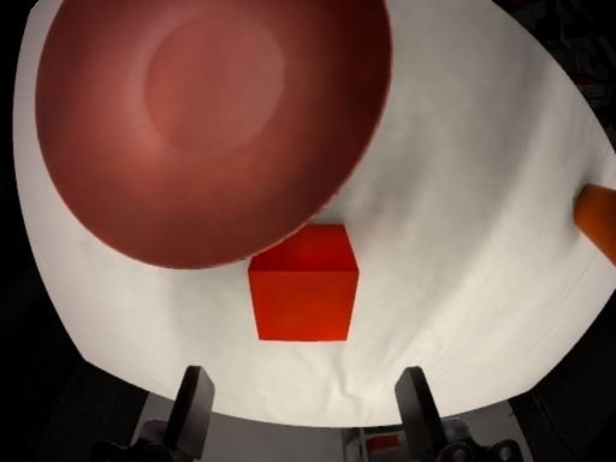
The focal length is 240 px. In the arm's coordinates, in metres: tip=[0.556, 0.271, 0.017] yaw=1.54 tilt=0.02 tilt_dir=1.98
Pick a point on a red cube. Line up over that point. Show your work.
Red cube: at (319, 270)
Spot straight below the gripper: (306, 311)
Gap right in the image ≈ 0.007 m
Gap up in the image ≈ 0.026 m
Image right, in the arm's axes = (cos(yaw), sin(yaw)) = (cos(1.54), sin(1.54)) = (0.031, 1.000)
Image up, in the arm's axes = (-sin(yaw), cos(yaw)) = (-1.000, 0.031)
Move = gap right * image right + gap up * image up = 0.007 * (0.031, 1.000) + 0.026 * (-1.000, 0.031) = (-0.026, 0.008) m
Target = tip + move = (0.556, 0.271) + (-0.026, 0.008) = (0.530, 0.279) m
Distance to move = sqrt((-0.026)^2 + 0.008^2) = 0.027 m
Lined up before the move (within 0.02 m)? 0.027 >= 0.02, so no
